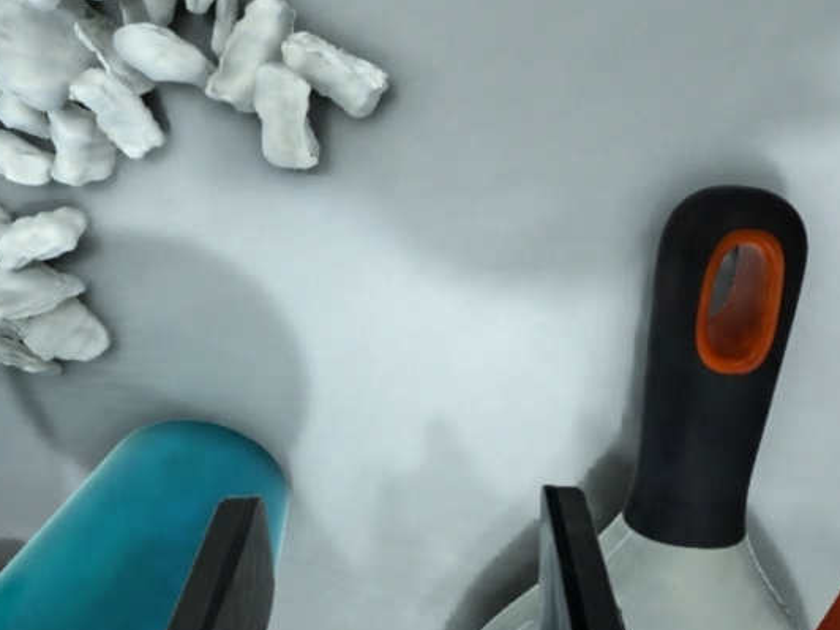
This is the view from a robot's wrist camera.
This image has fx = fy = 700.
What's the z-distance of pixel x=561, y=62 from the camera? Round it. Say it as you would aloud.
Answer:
Eighteen centimetres.
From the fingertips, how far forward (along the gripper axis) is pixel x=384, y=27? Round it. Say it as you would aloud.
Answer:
Ten centimetres.
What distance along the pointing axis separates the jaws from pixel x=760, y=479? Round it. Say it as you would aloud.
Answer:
Ten centimetres.
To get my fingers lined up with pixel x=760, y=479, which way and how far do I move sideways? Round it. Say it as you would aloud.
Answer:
Right: eleven centimetres.
